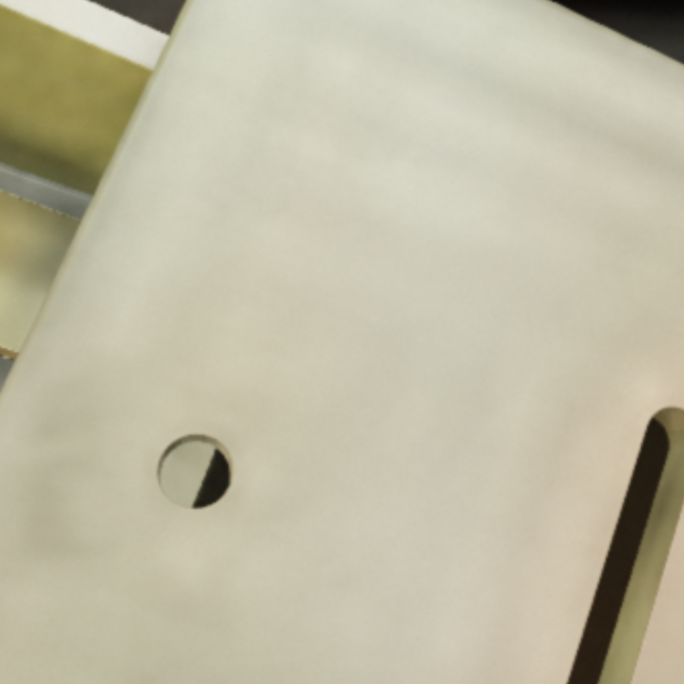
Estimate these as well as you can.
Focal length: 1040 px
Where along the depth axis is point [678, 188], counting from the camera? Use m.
Maybe 0.132 metres.
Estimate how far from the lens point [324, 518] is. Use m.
Around 0.119 metres.
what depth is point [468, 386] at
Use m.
Point [468, 386] sits about 0.124 metres away.
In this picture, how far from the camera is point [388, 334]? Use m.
Close to 0.123 metres.
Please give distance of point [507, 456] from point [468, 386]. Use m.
roughly 0.010 metres
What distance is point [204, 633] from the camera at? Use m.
I'd say 0.115 metres.
